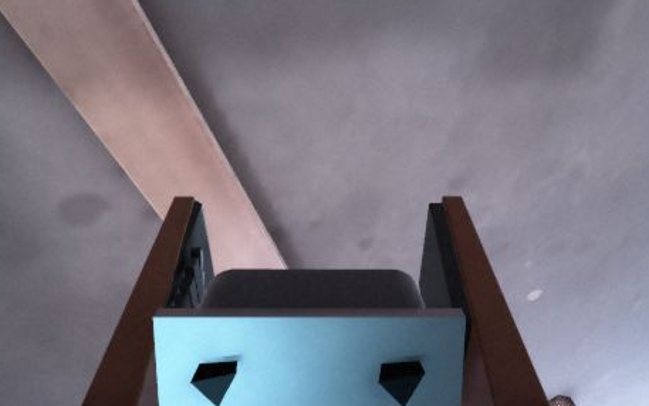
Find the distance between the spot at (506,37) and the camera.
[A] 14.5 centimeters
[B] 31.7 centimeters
B
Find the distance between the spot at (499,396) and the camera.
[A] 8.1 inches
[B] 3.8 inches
B
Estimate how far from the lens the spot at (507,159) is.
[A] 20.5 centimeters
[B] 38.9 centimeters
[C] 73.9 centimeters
B
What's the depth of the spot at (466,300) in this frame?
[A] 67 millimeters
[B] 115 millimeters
B
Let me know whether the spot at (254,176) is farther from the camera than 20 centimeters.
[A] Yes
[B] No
A
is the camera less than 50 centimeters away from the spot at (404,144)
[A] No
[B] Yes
B
